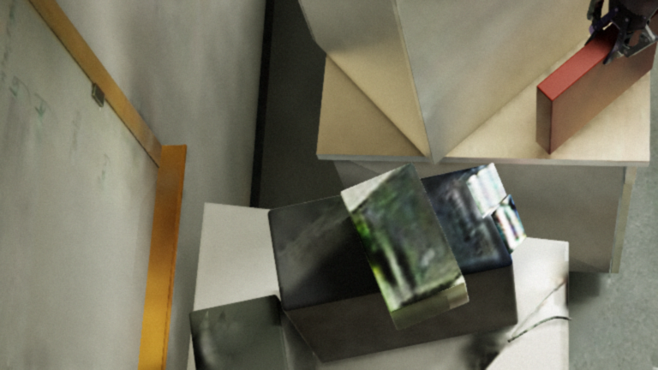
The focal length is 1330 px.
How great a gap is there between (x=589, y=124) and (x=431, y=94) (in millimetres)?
409

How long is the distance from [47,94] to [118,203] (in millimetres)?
380

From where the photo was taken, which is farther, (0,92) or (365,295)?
(365,295)

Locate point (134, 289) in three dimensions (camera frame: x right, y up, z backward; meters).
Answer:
(-0.362, -0.193, -2.467)

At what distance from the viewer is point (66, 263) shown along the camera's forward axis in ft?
6.965

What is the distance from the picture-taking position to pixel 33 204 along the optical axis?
199.0cm

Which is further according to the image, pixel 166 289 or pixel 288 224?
pixel 166 289

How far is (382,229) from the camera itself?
2.154m

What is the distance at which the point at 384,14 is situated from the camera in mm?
2071

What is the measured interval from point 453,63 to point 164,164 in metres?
0.666

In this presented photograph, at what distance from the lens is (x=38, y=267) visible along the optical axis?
2.009 metres

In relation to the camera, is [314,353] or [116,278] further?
[314,353]

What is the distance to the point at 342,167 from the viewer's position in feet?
8.942

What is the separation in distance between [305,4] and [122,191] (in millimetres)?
499

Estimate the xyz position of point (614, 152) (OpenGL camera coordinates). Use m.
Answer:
(0.543, 0.061, -2.524)

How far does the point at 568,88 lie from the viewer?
228.2cm

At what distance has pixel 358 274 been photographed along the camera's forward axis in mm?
2259
